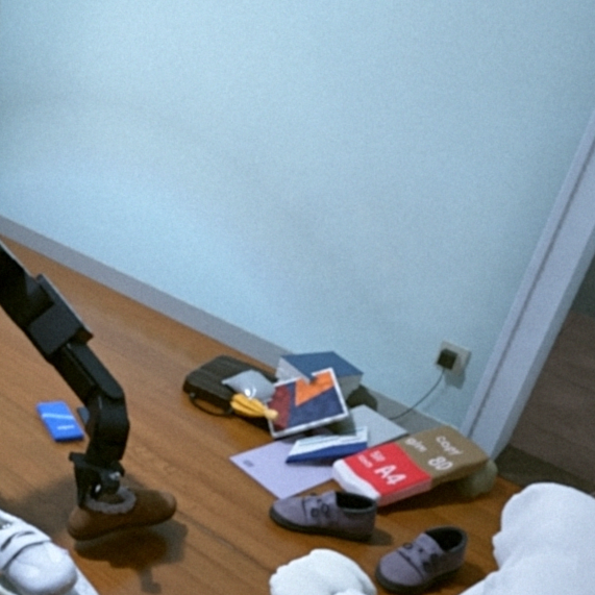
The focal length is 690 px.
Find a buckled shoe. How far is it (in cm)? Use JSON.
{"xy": [360, 520], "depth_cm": 159.1}
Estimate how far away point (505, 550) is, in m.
0.584
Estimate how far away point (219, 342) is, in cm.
250.2
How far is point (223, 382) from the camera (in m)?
2.086
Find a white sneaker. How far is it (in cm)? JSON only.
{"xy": [25, 563], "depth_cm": 112.1}
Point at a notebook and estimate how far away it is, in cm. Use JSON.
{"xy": [317, 402], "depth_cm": 196.9}
